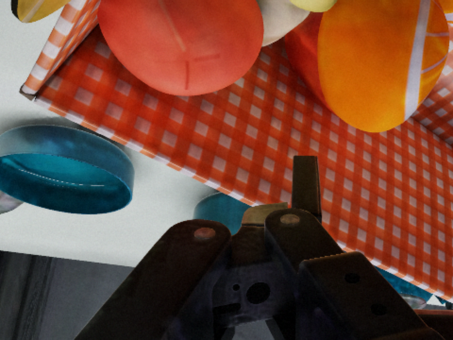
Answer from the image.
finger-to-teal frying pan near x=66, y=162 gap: 15.4 inches
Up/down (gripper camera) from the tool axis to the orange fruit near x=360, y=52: Up
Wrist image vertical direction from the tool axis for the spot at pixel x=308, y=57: Up
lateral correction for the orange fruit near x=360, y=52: Left
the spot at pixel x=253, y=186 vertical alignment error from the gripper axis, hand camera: Down 0.9 inches
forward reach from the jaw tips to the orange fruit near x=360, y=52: 1.0 inches
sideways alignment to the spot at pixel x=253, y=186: Left 2.0 inches
